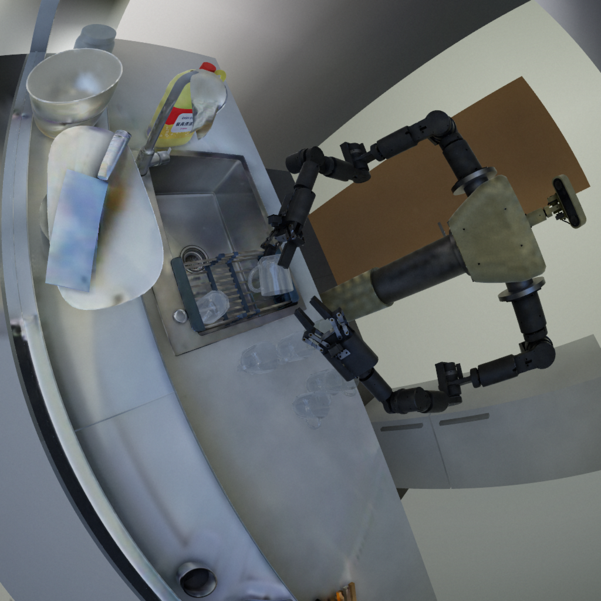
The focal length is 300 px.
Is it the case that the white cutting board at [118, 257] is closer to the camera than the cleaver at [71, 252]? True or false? false
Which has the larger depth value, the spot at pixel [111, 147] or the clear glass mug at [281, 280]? the clear glass mug at [281, 280]
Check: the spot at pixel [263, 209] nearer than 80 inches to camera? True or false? true
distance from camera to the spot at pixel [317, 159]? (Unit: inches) 29.6 inches
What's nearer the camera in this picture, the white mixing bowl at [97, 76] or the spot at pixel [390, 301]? the white mixing bowl at [97, 76]
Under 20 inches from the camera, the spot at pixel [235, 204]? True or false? false
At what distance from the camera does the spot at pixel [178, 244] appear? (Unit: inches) 37.5 inches
